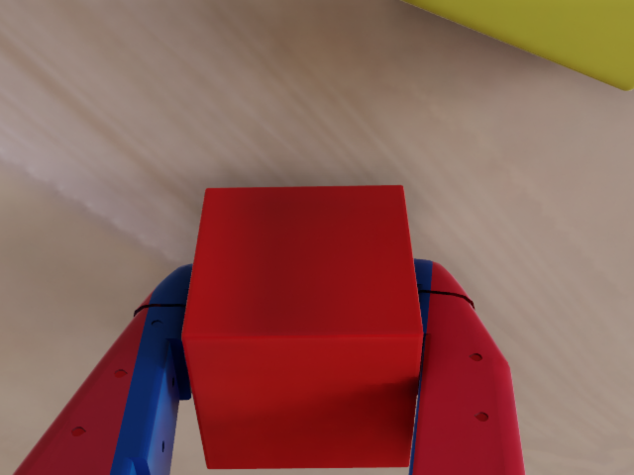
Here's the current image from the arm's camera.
Please tell me the depth of the point at (109, 293) as seen from the camera. Reply in plain English.

From where the picture was taken, the point at (109, 293) is about 0.164 m away.

Work out how far the red cube @ (283, 353) is from the camera's viewpoint. Reply in plain English.

Seen from the camera, the red cube @ (283, 353) lies at a depth of 0.103 m.

Can you measure the red cube @ (283, 353) to the point at (555, 362)? Reply in plain English.

The segment joining the red cube @ (283, 353) and the point at (555, 362) has a length of 0.095 m.

So is the point at (547, 240) further from the camera than 0.3 m, would you say?

No

By what amount is the point at (544, 343) deeper than the point at (347, 356)? Reply in plain English.

Along the viewing axis, the point at (544, 343) lies beyond the point at (347, 356) by 0.071 m.

Range to the point at (555, 362)? Reply in plain English.

The point at (555, 362) sits 0.178 m from the camera.

